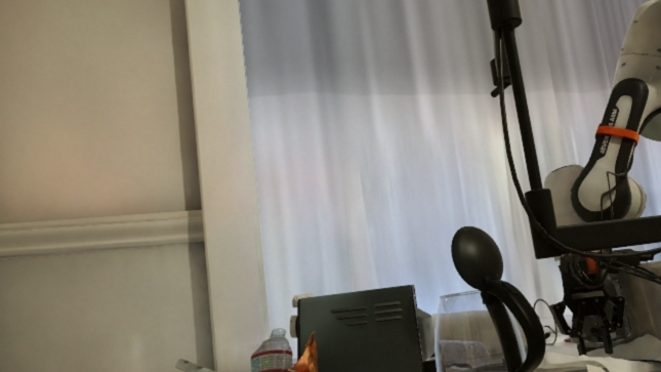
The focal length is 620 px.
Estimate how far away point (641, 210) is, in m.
1.128
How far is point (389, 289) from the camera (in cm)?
110.7
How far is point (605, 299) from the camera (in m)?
1.157
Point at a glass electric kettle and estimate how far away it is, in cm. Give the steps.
Position in the image: (470, 348)
Endpoints: (436, 316), (538, 316)
Apparent size = 538 - 436 = 102 px
Real size ~ 17.4 cm
Depth = focal length * real size / apparent size = 620 * 17.4 / 102 = 105.8 cm
